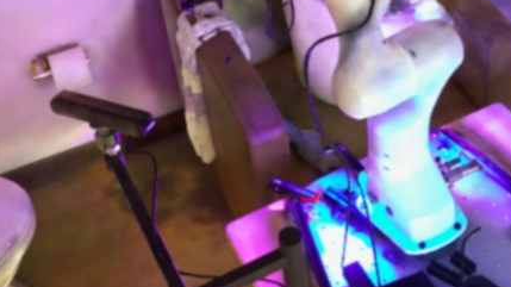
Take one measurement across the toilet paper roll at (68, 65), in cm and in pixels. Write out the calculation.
Physical size ≈ 11.6 cm
Endpoints: (64, 51), (75, 89)
Apparent size = √((75 - 64)² + (89 - 51)²) = 40 px
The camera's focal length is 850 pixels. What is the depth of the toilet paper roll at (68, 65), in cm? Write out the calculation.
Distance = focal length · physical size / apparent size = 850 · 11.6 / 40 = 246.5 cm
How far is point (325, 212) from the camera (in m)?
1.720
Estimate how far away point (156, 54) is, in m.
2.706
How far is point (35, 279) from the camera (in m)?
2.550
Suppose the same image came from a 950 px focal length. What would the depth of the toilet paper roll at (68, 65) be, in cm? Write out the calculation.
Distance = focal length · physical size / apparent size = 950 · 11.6 / 40 = 275.5 cm
